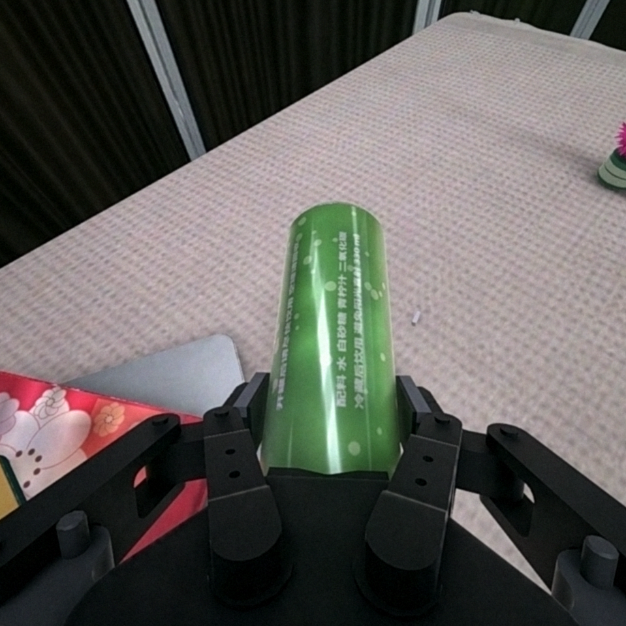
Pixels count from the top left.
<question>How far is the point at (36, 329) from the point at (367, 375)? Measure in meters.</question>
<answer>0.294 meters</answer>
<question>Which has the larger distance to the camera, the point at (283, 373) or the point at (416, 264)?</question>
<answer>the point at (416, 264)</answer>
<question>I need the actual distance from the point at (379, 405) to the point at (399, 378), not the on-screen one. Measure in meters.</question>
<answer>0.027 meters</answer>
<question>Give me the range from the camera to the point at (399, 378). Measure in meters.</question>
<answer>0.143 meters</answer>
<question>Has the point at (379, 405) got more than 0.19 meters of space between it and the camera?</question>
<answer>no</answer>
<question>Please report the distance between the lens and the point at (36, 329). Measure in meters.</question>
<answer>0.278 meters</answer>
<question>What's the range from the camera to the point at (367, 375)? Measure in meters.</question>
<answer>0.124 meters</answer>
